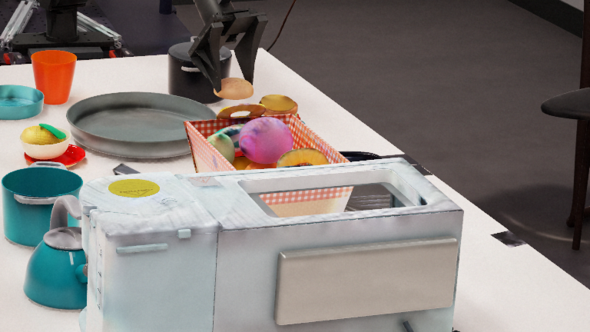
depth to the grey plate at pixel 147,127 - 9.4 feet.
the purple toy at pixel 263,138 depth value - 8.4 feet.
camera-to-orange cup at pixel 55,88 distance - 9.6 feet.
